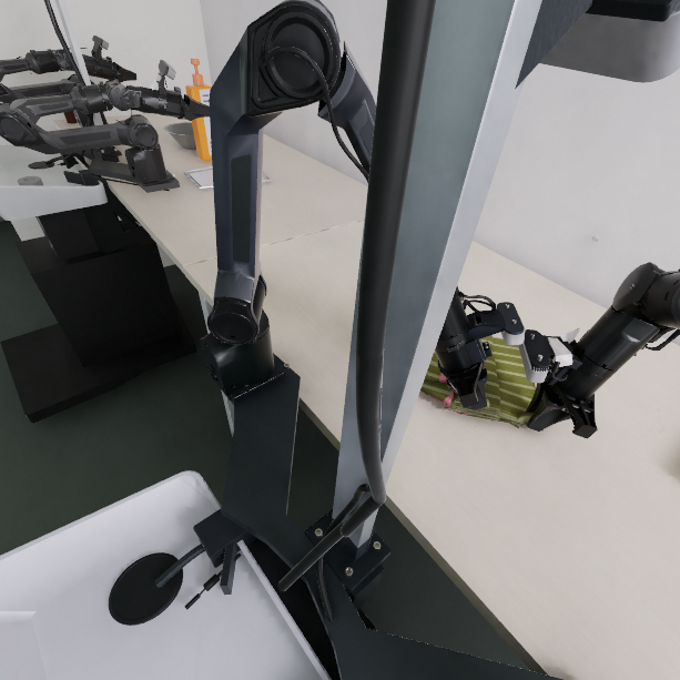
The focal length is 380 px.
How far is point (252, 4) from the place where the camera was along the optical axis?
146.7 centimetres

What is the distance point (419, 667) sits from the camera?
331mm

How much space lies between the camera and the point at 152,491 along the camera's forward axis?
46.8cm

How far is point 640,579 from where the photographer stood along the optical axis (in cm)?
41.7

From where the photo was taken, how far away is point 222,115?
0.349 meters

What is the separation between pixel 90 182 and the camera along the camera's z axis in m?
1.228

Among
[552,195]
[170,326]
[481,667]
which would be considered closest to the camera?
[481,667]

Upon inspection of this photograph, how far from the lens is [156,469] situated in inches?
50.85

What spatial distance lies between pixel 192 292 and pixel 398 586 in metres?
1.707

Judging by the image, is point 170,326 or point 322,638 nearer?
point 322,638

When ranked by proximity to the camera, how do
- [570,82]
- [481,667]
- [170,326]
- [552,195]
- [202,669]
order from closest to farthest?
[481,667] → [202,669] → [570,82] → [552,195] → [170,326]

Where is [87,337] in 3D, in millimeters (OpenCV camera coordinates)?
(-960, 0, 1482)

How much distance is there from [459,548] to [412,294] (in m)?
0.403

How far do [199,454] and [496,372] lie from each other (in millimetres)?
1100

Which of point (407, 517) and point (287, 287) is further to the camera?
point (287, 287)

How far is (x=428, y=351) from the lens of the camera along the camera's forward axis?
17.5cm

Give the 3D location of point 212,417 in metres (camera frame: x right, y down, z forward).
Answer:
(-0.490, 0.307, 1.470)

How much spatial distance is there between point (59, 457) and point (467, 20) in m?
1.636

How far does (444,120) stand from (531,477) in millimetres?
527

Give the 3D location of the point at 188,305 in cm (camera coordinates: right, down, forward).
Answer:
(-77.9, -16.6, 200.0)

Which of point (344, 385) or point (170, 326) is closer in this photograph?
point (344, 385)

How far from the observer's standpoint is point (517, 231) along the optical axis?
0.951m

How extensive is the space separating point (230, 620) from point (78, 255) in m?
1.379
